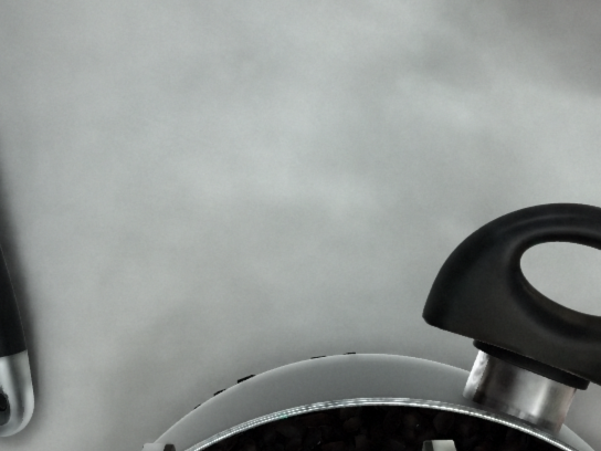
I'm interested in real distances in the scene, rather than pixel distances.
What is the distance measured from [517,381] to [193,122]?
175mm

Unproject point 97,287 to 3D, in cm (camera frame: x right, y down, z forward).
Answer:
(-8.7, 2.7, 38.3)

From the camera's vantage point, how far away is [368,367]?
320mm

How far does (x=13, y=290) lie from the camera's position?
38.4 cm

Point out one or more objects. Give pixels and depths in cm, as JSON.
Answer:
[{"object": "black pot", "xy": [487, 276], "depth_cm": 27.0}]

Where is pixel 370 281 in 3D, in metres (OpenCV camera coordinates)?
(0.030, 0.024, 0.382)

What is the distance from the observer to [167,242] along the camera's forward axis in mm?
382

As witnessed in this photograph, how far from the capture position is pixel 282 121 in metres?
0.377

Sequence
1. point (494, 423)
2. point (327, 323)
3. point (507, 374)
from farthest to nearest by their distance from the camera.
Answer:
point (327, 323), point (494, 423), point (507, 374)

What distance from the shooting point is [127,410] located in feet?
1.272

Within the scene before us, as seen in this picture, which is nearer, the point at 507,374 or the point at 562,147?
the point at 507,374

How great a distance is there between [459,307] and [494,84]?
134 millimetres

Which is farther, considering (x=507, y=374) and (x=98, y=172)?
(x=98, y=172)

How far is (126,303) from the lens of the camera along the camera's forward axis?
38.4 cm

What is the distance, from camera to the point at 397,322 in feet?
1.257

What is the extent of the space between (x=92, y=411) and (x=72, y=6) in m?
0.172

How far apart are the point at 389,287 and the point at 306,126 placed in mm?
77

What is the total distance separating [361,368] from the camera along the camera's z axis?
1.046ft
